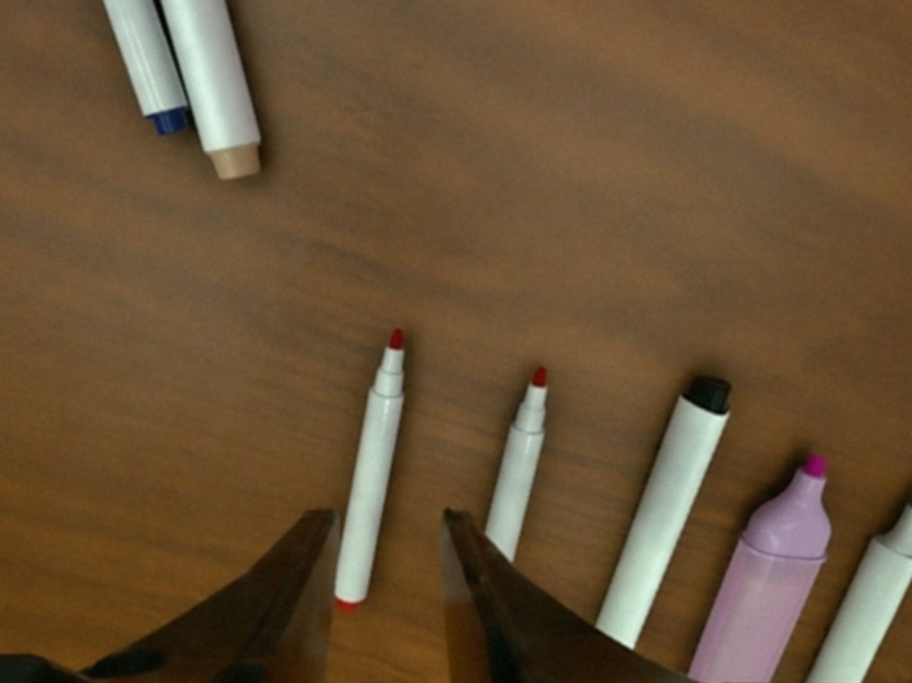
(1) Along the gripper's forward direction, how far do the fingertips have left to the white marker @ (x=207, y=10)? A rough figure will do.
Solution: 8 cm.
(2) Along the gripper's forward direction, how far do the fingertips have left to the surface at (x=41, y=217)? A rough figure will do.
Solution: 7 cm.
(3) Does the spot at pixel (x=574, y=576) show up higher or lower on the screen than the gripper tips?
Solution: Lower.
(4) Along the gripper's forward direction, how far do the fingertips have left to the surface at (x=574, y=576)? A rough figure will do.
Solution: 3 cm.
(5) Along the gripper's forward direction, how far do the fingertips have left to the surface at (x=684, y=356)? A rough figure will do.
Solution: 6 cm.
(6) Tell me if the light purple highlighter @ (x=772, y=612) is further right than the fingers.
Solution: Yes.
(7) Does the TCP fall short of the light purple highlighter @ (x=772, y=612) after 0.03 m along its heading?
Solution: No.
